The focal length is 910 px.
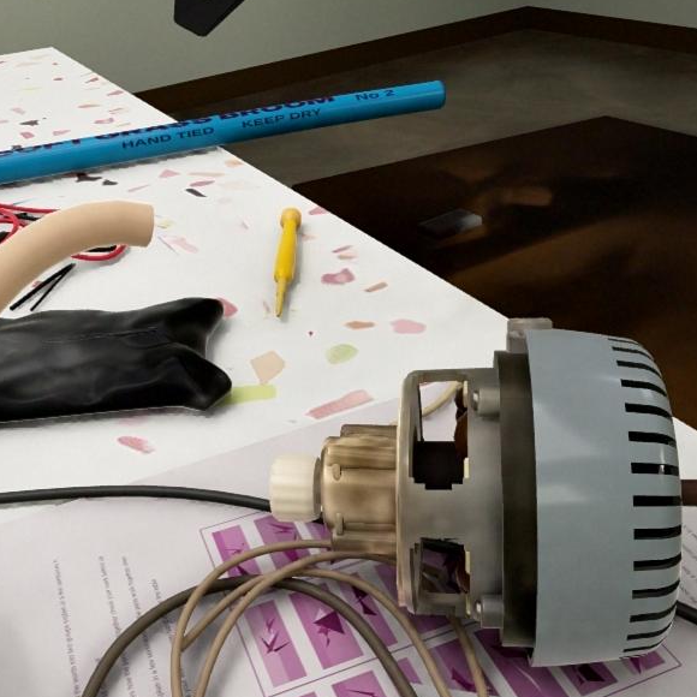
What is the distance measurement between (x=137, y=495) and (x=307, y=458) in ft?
0.360

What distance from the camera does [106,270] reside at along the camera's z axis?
0.564m

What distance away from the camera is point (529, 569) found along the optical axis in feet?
0.793

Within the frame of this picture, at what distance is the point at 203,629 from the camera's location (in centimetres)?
29.9

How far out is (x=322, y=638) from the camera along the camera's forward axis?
0.988ft

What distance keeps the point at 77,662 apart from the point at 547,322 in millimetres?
185

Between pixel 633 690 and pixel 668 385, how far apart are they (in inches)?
60.51

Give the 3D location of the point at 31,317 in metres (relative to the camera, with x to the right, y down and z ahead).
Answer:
(-0.166, -0.016, 0.477)

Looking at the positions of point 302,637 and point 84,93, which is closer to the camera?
point 302,637

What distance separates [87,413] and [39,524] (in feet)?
0.242

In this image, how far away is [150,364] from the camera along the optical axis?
422mm

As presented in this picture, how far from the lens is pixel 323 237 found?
0.591 m

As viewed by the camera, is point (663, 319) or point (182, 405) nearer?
point (182, 405)

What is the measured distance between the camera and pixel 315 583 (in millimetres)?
323

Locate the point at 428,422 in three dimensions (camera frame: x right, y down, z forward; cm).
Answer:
(3.5, 3.2, 40.3)

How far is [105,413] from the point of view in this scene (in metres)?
0.425

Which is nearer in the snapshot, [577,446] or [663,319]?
[577,446]
